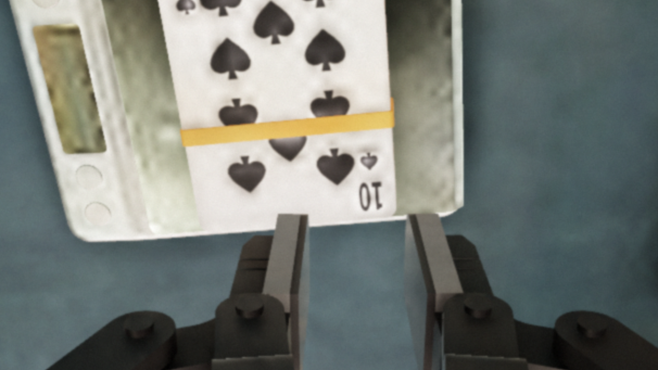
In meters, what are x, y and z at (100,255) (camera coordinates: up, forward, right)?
(-0.024, 0.288, -0.079)

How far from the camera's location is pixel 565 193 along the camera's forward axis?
0.914 ft

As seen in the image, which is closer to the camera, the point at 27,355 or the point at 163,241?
the point at 163,241

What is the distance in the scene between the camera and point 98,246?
0.939ft

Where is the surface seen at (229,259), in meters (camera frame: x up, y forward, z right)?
(-0.026, 0.289, -0.034)

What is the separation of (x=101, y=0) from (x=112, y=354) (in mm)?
128

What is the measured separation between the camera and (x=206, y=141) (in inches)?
9.06

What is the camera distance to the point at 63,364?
13.1 cm

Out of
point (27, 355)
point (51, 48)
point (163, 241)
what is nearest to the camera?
point (51, 48)

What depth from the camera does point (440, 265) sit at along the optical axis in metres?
0.162

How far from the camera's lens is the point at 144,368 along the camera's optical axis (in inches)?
5.22

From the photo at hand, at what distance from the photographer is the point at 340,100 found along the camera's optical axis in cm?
22.6

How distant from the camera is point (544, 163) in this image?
27.4 centimetres

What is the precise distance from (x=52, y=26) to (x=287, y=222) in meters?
0.105

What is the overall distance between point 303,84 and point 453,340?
0.105 metres

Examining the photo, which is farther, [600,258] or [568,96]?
[600,258]

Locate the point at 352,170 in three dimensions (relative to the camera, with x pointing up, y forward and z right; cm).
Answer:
(0.4, 23.5, 0.7)

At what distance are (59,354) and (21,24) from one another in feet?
0.422

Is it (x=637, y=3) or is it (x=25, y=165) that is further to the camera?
(x=25, y=165)

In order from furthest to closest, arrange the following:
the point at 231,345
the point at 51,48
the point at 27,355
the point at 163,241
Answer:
the point at 27,355
the point at 163,241
the point at 51,48
the point at 231,345

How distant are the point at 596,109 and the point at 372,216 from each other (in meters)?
0.083

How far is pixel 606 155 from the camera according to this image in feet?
0.894

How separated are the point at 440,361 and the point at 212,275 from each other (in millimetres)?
156
